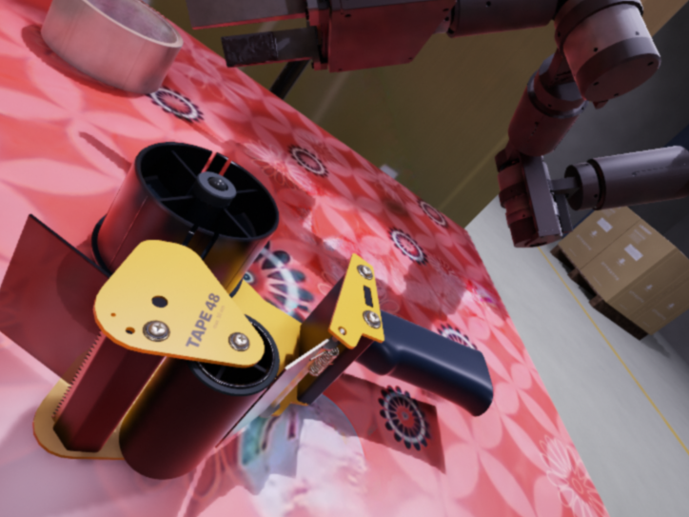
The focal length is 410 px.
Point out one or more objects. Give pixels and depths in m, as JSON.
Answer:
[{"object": "beige tape roll", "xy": [140, 57], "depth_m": 0.331}]

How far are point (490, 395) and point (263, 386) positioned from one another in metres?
0.17

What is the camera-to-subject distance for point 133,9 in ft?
1.22

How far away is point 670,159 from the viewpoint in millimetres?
489

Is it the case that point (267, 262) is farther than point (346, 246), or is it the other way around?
point (346, 246)

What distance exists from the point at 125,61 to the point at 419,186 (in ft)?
2.54

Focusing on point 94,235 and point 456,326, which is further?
point 456,326

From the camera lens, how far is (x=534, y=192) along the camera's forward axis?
0.50 meters

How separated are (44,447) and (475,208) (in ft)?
3.35

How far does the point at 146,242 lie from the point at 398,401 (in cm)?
19.5

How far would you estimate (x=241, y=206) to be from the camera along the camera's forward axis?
253mm

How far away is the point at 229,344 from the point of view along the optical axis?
0.482ft

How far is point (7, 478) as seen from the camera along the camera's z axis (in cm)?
14.9

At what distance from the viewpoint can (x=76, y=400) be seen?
0.15m

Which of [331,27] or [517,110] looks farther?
[517,110]

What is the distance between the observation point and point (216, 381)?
139mm

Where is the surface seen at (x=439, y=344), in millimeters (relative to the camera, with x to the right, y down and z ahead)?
(62, 54, 262)

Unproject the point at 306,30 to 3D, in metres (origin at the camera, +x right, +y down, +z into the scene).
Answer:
(-0.032, -0.204, 0.361)
